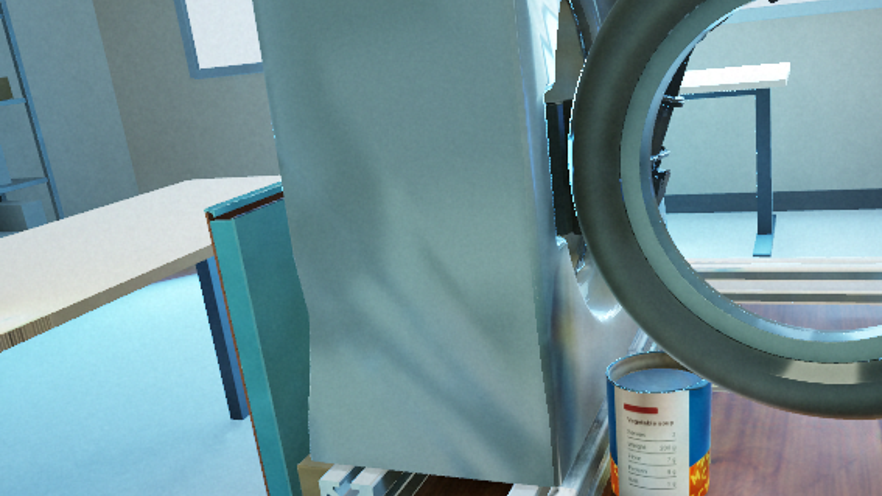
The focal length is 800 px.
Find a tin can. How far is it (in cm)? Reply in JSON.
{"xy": [663, 448], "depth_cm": 48.3}
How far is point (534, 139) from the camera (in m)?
0.411
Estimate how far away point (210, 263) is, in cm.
223.8
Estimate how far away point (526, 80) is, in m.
0.399
